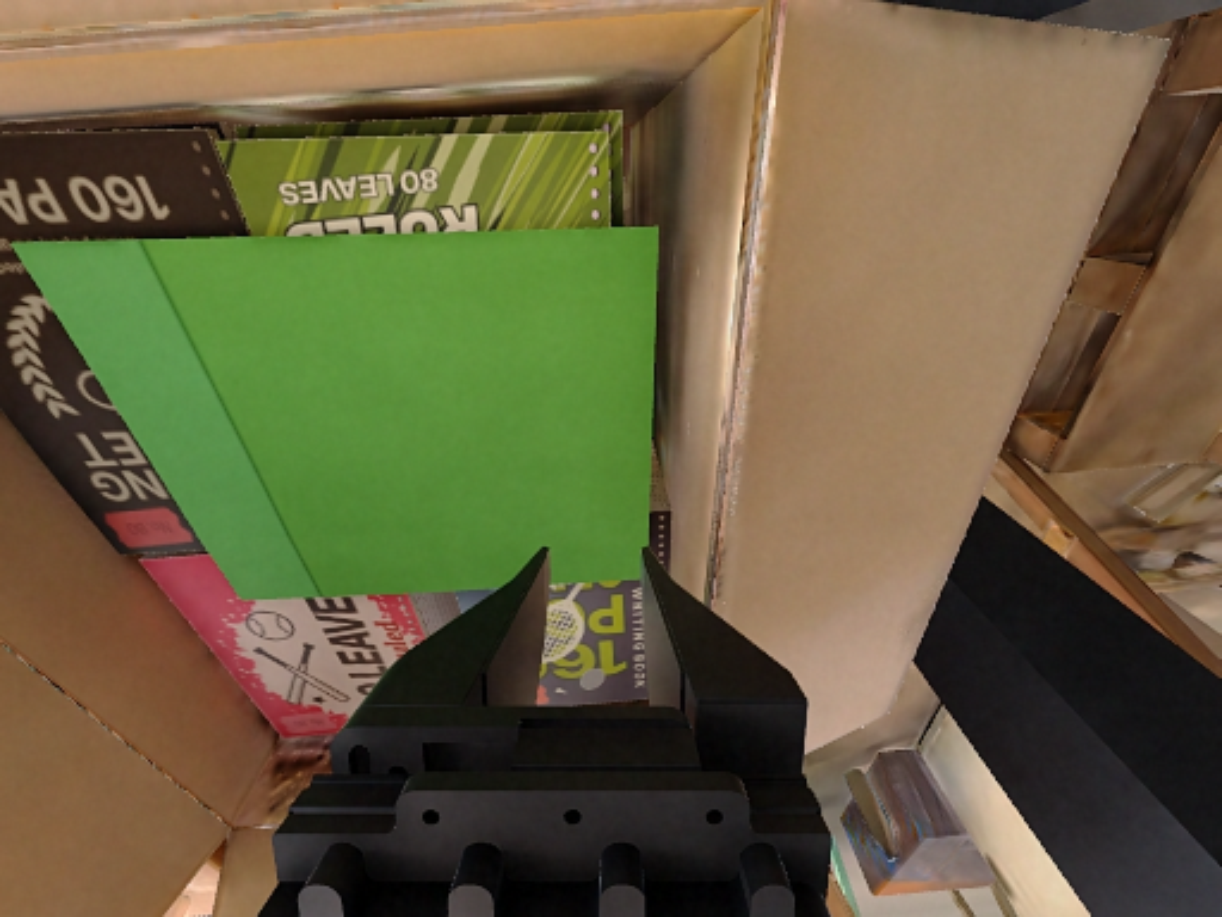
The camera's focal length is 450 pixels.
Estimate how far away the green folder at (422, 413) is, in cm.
22.1
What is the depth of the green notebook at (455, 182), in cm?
17.4
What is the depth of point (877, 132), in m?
0.132
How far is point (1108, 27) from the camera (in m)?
0.386
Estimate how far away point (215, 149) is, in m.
0.171
